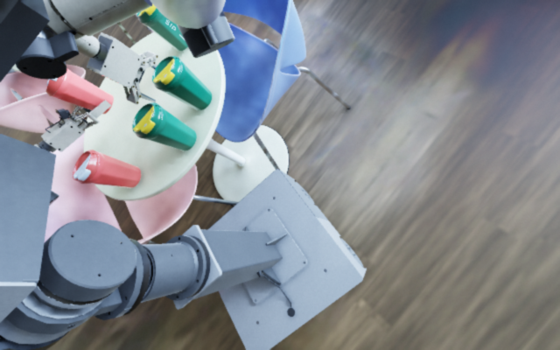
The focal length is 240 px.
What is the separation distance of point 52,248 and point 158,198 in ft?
2.62

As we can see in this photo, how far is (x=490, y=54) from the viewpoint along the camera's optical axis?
1036 millimetres

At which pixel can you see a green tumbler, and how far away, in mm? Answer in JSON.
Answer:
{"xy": [178, 137], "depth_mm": 591}

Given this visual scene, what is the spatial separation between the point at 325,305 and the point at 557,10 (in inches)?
58.96

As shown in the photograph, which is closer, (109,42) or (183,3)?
(183,3)

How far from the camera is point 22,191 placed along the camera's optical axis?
0.771 ft

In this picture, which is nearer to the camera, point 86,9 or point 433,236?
point 86,9

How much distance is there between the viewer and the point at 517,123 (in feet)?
3.10

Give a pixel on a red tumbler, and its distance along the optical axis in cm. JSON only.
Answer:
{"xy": [92, 95], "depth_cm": 67.6}

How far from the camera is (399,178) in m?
1.06

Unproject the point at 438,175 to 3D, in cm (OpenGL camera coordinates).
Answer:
(67.1, -0.2, -100.6)

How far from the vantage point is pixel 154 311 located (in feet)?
4.58

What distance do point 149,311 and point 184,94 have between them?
1.41 meters

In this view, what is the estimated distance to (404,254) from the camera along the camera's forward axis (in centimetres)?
98.8

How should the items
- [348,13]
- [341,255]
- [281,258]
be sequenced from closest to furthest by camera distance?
[341,255] → [281,258] → [348,13]

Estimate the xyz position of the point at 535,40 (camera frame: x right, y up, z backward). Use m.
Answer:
(1.058, 0.555, -0.984)

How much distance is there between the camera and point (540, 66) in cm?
95.8

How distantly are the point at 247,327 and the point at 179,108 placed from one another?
79.2 centimetres

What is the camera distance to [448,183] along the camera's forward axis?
986mm
